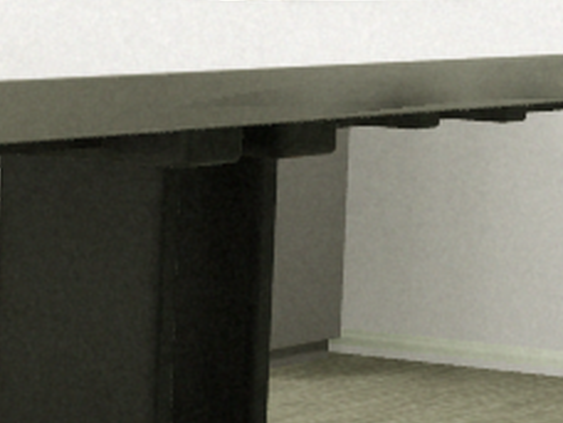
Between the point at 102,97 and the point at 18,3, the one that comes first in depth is the point at 102,97.
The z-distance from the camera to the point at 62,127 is 5.9ft.
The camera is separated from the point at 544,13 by 9.8ft.
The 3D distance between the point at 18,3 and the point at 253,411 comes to 1.2ft.
